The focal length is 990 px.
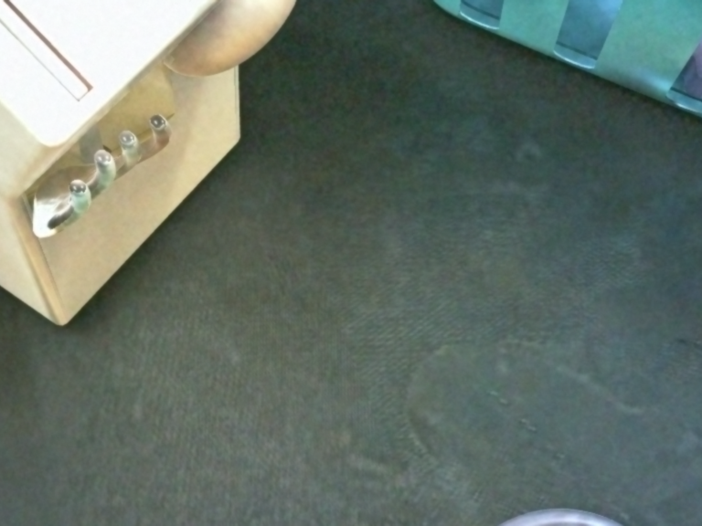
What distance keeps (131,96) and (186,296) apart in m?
0.053

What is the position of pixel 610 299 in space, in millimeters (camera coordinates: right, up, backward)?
(69, -10, -262)

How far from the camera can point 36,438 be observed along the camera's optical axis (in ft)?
0.767

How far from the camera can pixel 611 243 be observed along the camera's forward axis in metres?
0.270

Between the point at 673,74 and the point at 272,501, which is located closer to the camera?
the point at 272,501

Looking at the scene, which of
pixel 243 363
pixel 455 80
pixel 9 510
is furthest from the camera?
pixel 455 80

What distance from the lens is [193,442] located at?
236mm

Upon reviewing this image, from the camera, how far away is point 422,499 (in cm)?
23.3

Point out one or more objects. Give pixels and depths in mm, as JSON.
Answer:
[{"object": "toy fork", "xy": [57, 202], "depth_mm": 180}]

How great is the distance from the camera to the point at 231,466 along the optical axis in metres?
0.234

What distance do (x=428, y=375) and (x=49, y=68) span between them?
0.427 feet

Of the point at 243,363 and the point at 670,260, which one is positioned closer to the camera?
the point at 243,363

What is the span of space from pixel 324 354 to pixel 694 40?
12.6 cm

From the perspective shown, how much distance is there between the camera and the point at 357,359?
9.79 inches

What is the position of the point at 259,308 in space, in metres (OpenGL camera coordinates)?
(-0.023, -0.012, -0.253)

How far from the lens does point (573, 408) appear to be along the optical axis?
24.7 centimetres

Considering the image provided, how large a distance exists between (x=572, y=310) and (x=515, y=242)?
2.5 centimetres

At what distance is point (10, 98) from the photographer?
5.88 inches
